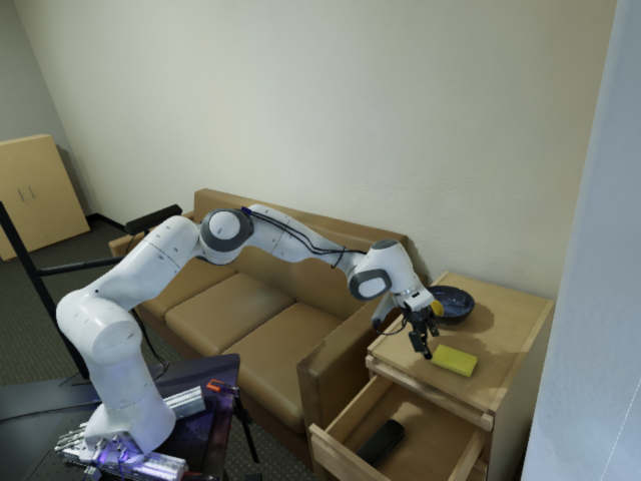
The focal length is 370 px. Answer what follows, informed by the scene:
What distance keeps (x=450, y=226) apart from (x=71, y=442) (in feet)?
4.606

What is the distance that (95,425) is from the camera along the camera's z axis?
2.784ft

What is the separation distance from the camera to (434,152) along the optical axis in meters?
1.410

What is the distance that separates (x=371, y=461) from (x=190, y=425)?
503mm

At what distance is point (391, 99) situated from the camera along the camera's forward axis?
4.730 feet

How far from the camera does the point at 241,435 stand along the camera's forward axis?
177.4 cm

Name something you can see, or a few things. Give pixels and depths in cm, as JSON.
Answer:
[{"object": "yellow sponge", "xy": [465, 365], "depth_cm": 106.2}]

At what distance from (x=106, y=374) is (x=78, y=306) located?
153 millimetres

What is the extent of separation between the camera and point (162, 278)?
2.677 feet

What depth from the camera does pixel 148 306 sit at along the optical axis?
2.189 meters

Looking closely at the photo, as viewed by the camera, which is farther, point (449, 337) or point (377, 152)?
point (377, 152)

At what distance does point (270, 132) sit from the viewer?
1.979m

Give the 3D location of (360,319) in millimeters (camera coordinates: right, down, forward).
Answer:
(149, 297, 1398)

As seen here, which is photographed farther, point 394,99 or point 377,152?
point 377,152

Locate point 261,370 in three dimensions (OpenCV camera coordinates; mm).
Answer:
(-249, 549, 1555)

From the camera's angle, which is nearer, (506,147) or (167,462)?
(167,462)

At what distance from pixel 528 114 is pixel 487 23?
0.304m

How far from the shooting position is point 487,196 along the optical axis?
1342mm
